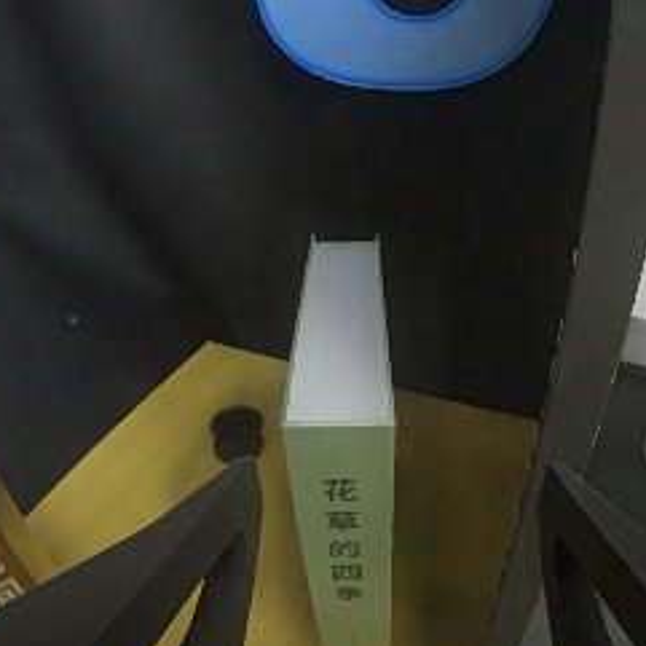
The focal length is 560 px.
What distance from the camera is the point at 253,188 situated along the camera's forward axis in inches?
26.03

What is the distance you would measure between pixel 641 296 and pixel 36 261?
2.828 ft

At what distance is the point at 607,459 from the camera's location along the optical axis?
1.120 feet

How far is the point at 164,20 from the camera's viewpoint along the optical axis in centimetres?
57.0

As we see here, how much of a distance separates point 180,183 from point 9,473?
0.680 m

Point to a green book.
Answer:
[331, 510]

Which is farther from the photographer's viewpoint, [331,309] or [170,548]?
[331,309]

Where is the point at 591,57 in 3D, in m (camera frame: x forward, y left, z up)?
(0.432, -0.235, 0.250)

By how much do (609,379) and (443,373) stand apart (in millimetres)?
549

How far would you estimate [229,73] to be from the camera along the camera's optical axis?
59.4 cm

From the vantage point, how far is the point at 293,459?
205 mm

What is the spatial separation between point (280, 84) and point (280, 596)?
51.3 cm

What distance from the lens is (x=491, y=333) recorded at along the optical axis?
612mm

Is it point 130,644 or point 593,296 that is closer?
point 130,644

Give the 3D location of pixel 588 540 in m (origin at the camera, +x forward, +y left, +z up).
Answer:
(0.074, -0.039, -0.034)

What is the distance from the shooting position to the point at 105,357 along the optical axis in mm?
882

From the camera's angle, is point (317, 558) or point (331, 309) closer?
point (317, 558)

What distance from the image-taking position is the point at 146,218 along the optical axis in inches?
27.92
